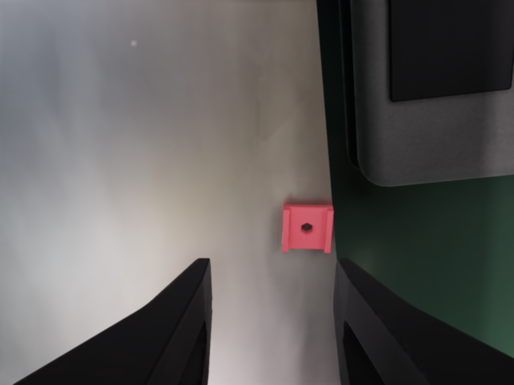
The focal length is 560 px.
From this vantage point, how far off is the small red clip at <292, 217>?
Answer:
That's 15.5 cm.
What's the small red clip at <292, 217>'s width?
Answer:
My estimate is 1.4 cm.
